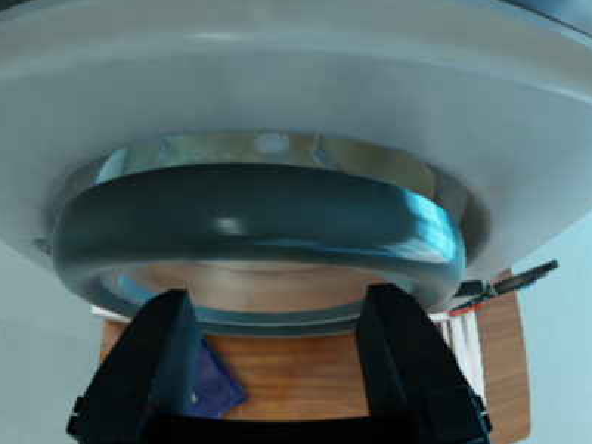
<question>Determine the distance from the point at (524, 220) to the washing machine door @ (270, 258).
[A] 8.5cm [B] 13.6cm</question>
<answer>B</answer>
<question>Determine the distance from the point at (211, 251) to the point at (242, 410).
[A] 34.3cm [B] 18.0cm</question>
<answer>A</answer>
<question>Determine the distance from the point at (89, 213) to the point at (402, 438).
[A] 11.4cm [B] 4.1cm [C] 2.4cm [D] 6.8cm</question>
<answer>A</answer>
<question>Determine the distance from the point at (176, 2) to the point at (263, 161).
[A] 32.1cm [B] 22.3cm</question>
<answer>B</answer>
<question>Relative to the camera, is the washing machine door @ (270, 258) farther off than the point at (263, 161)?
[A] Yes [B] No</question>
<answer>B</answer>
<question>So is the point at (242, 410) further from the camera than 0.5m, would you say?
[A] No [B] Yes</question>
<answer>A</answer>
